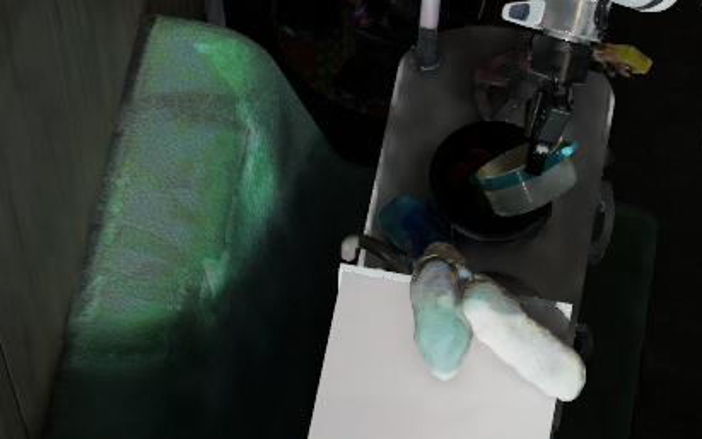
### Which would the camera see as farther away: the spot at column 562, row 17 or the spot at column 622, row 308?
The farther one is the spot at column 622, row 308.

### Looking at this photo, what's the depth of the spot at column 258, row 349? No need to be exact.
The camera is 4.5 m from the spot at column 258, row 349.

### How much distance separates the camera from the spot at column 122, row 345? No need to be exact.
I'd estimate 4.3 m.

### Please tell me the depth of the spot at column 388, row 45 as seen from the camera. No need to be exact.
5.0 m from the camera.

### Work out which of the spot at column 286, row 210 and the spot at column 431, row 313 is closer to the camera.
The spot at column 431, row 313 is the nearer one.

